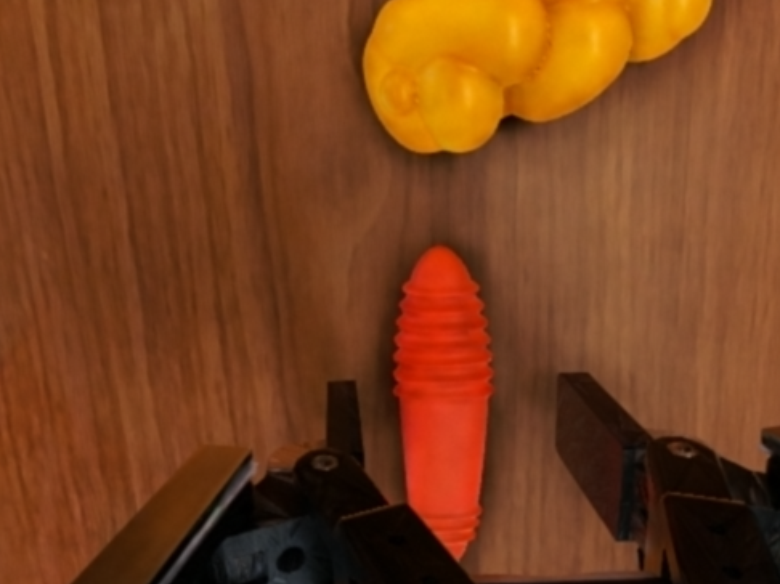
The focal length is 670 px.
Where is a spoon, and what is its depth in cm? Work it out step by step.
Position in the image: (445, 326)
Endpoints: (400, 403), (487, 403)
Span in pixels = 487 - 400 = 87 px
True span ~ 2.1 cm
Depth = focal length * true span / span in pixels = 670 * 2.1 / 87 = 16.2 cm
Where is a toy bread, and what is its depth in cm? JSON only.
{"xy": [482, 45], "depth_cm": 13.0}
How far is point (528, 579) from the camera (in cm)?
9.3
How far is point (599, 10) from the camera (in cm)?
13.0
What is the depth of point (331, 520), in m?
0.102
